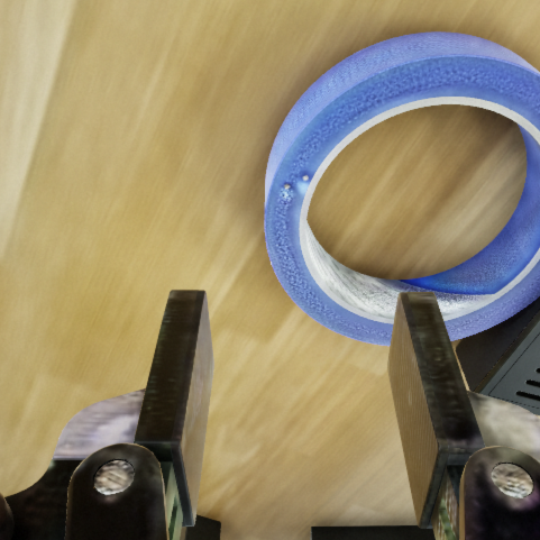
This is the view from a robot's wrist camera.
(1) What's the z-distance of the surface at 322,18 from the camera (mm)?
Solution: Around 167 mm.
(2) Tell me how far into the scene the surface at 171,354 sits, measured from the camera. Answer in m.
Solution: Estimated at 0.096 m.
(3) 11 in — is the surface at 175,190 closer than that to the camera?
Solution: Yes
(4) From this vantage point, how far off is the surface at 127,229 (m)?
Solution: Maybe 0.208 m.
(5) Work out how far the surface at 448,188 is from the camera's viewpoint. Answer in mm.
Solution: Looks like 198 mm.
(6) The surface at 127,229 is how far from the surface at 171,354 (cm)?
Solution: Roughly 12.1 cm in a straight line.
